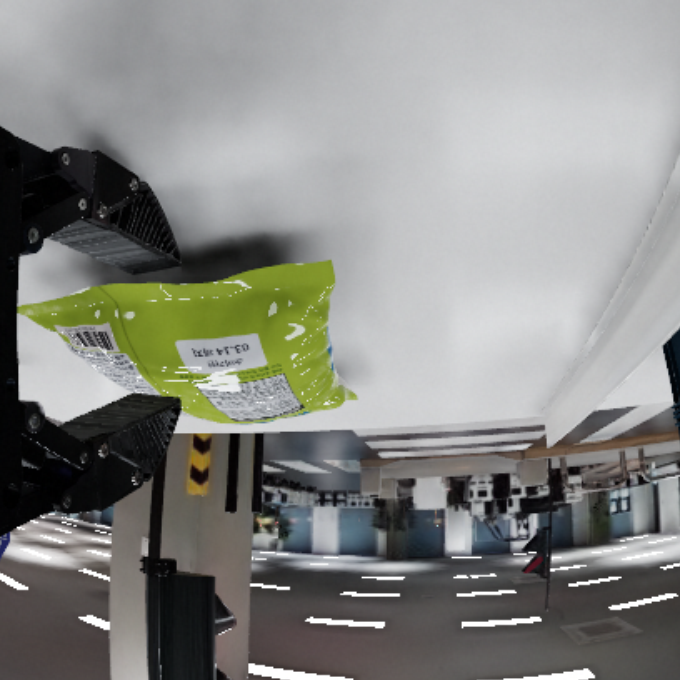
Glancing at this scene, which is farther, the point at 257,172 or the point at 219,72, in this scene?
the point at 257,172

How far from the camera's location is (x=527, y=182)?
0.146 m

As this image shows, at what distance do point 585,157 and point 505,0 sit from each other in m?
0.072

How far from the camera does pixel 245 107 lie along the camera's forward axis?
0.119 m

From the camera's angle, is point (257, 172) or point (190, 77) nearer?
point (190, 77)

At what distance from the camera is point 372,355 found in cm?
31.7

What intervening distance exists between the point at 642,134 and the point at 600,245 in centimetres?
7.4

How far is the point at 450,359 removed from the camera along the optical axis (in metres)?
0.322

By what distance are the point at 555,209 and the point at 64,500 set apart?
0.691 feet

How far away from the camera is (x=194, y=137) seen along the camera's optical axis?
0.128 m

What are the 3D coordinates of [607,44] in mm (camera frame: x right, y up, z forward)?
(82, 91, 85)

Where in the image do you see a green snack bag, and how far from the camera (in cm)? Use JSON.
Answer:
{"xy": [235, 344], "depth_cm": 18.4}

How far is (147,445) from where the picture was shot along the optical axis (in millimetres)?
145

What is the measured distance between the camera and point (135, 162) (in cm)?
13.6

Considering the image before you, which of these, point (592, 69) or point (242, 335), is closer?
point (592, 69)

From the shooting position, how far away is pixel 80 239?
4.88 inches

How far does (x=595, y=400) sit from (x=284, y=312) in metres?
0.262

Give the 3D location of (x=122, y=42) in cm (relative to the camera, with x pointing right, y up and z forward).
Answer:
(-6.3, 9.0, 8.9)
